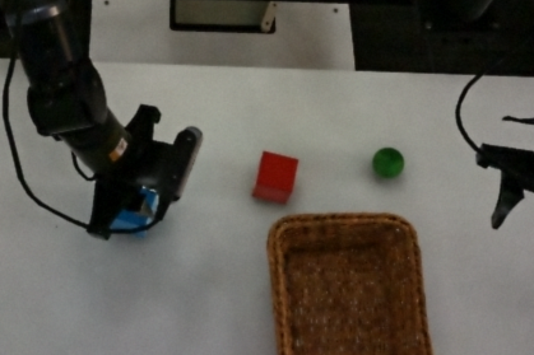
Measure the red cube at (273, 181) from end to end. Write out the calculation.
Actual size: about 6.6 cm
Edges: (269, 201), (280, 155)
Size in pixels = sqrt((280 - 269)^2 + (201 - 155)^2) = 47 px
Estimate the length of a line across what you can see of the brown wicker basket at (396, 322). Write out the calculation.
Actual size: about 18.7 cm
Edges: (276, 340), (428, 328)
Size in pixels = sqrt((428 - 276)^2 + (340 - 328)^2) = 152 px
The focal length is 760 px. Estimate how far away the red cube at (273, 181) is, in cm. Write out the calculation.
Distance = focal length * actual size / size in pixels = 760 * 6.6 / 47 = 106.7 cm
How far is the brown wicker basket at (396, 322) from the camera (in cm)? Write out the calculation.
Distance = focal length * actual size / size in pixels = 760 * 18.7 / 152 = 93.5 cm
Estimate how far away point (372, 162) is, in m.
1.054
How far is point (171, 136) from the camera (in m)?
1.070
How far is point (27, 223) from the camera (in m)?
1.001
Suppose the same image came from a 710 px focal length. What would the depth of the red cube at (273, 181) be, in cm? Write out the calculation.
Distance = focal length * actual size / size in pixels = 710 * 6.6 / 47 = 99.7 cm
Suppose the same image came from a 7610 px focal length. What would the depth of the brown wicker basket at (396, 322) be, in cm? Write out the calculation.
Distance = focal length * actual size / size in pixels = 7610 * 18.7 / 152 = 936.2 cm
